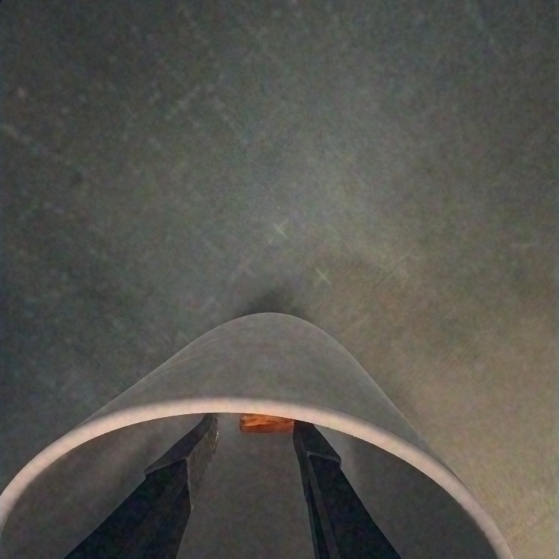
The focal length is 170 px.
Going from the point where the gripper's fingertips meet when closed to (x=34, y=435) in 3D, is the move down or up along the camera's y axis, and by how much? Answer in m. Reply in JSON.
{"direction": "down", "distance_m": 0.069}

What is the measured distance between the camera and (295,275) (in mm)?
140

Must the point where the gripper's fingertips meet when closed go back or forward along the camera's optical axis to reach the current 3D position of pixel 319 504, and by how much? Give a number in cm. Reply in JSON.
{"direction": "back", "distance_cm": 4.0}

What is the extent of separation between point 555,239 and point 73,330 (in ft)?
1.317

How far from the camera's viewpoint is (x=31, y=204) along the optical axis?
0.139 meters

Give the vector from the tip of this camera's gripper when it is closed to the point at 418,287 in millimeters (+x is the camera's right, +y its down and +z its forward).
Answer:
(127, -74, 43)

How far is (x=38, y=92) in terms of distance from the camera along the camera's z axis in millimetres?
129

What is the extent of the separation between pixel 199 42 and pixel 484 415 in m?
0.375

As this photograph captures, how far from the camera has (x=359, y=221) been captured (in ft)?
0.439

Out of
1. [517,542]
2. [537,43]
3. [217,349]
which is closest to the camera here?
[217,349]

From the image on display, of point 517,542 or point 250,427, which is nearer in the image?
point 250,427

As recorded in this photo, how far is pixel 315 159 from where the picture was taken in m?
0.130

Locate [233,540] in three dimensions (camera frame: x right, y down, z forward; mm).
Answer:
(-23, 131, 86)

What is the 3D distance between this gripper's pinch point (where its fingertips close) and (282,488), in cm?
5.1

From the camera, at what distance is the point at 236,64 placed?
0.123 meters

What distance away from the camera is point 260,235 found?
137 mm

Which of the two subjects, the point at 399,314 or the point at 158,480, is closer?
the point at 158,480

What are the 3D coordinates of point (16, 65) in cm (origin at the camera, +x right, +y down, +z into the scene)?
(-19.6, -15.9, 12.7)

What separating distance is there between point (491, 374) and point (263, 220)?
23.2 cm

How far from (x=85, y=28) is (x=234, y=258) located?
195 millimetres

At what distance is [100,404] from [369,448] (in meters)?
0.225

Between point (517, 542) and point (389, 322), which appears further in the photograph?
point (517, 542)

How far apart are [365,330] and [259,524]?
132 mm

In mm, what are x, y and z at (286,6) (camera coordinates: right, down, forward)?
(5, -189, 119)

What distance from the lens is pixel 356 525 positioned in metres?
0.047

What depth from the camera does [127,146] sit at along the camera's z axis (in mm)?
132

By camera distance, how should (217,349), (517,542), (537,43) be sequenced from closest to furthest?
(217,349), (537,43), (517,542)
